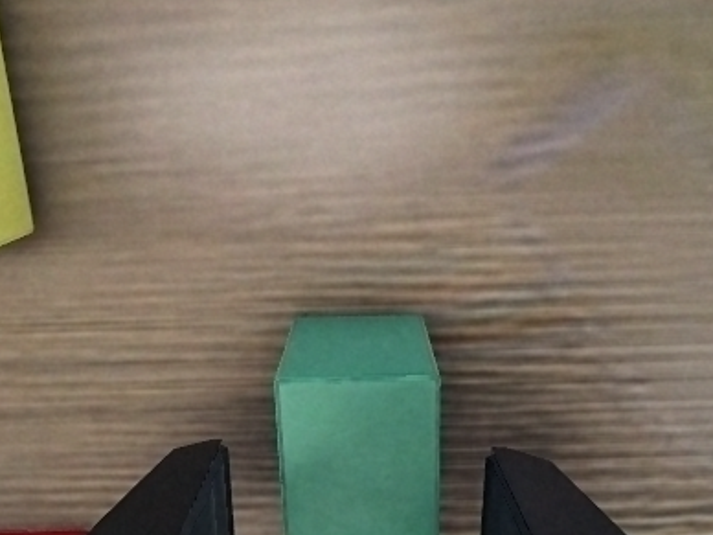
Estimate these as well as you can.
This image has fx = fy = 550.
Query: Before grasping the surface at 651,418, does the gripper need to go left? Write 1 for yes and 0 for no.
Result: 0
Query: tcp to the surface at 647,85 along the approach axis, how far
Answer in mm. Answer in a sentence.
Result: Along the gripper's pointing direction, the surface at 647,85 lies ahead of the fingertips by 18 mm.
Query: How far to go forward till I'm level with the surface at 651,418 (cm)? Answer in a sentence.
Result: Along the gripper's pointing direction, the surface at 651,418 lies ahead of the fingertips by 1.7 cm.
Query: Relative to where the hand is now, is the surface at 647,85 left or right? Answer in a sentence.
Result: To grasp the surface at 647,85, the jaws have to slide right.
